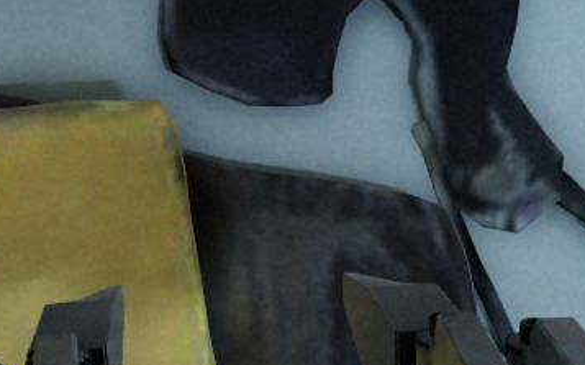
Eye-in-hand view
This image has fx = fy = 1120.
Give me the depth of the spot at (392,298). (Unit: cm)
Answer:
19.7 cm.
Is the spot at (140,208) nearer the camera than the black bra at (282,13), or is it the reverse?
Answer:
The spot at (140,208).
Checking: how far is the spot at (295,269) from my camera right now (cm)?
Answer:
28.6 cm.
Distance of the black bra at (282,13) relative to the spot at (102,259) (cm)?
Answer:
9.9 cm.
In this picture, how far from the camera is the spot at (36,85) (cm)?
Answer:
31.5 cm.
